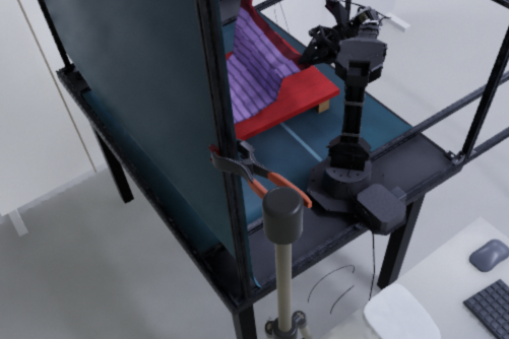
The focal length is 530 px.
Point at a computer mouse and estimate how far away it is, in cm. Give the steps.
Pixel: (493, 257)
Opposite edges: (474, 266), (504, 244)
Size in pixels = sqrt((504 - 474)^2 + (266 - 244)^2) = 37 px
Actual size: about 9.4 cm
Distance from the camera = focal length * actual size / size in pixels = 530 * 9.4 / 37 = 134.6 cm
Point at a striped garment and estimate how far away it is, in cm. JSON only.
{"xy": [260, 76], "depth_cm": 166.3}
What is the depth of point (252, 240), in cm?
145.8
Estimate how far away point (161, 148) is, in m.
1.39
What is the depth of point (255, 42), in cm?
167.1
